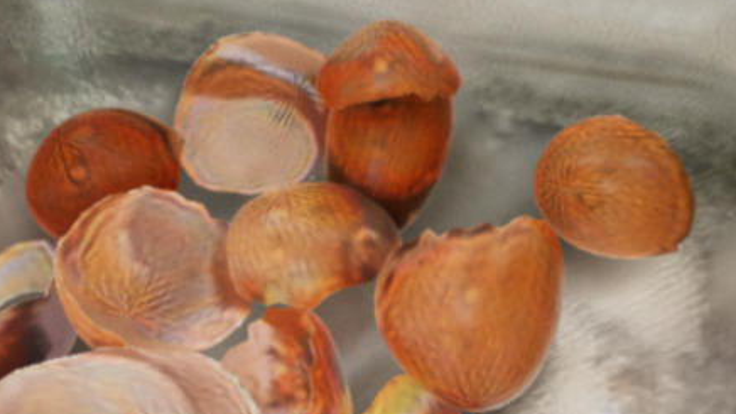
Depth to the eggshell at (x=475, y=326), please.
11.8 cm
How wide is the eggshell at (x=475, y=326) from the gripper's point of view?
4.0 cm
